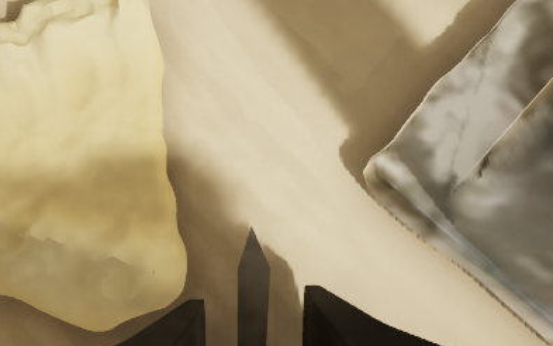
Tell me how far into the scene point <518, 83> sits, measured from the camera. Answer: Depth: 12.7 cm.
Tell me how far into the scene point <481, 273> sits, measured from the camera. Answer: Depth: 12.2 cm.
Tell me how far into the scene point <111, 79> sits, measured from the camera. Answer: Depth: 13.0 cm.
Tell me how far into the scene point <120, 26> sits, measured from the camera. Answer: Depth: 12.4 cm.
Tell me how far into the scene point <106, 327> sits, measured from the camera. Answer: Depth: 12.0 cm.
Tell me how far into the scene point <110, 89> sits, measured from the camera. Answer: Depth: 13.0 cm.
